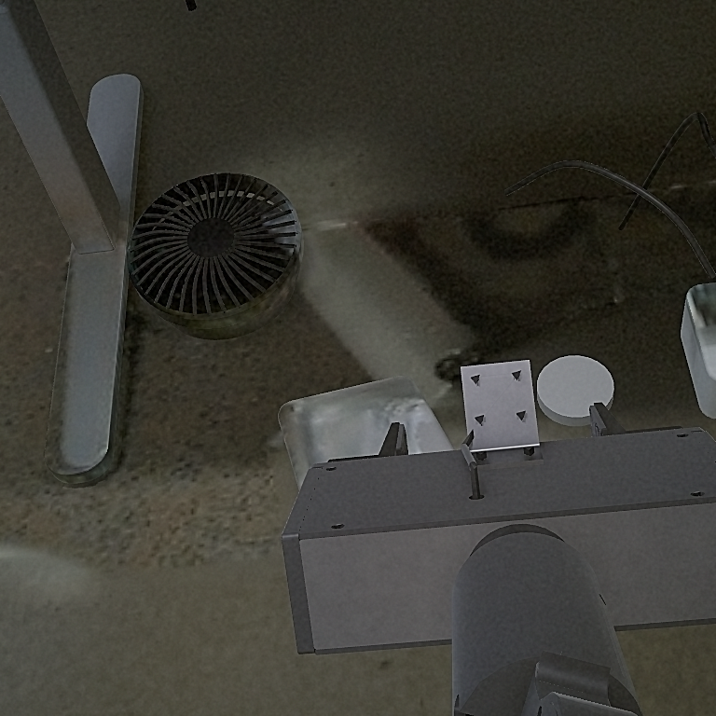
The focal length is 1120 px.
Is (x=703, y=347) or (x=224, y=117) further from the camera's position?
(x=224, y=117)

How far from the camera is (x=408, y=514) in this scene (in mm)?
380

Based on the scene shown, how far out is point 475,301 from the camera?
1.308 meters

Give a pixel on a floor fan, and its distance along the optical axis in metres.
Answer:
[196,250], 1.297 metres

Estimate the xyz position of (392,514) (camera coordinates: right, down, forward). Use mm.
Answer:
(12, 53, 382)

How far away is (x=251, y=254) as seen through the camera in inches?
52.08

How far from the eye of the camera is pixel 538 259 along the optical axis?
1334 millimetres

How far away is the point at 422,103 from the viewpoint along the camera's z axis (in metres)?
1.528

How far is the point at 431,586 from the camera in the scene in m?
0.375

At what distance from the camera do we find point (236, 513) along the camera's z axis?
1.178m

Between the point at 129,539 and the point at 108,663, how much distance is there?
0.135 m

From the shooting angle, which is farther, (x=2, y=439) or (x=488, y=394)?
(x=2, y=439)

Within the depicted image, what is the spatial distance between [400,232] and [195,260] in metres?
0.263

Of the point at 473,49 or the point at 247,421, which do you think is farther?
the point at 473,49

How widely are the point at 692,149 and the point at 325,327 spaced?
0.518 m

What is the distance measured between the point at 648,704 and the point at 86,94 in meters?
1.144

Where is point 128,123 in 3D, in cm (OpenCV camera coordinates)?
(-31.4, -32.0, 153.6)

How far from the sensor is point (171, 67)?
164.9 cm
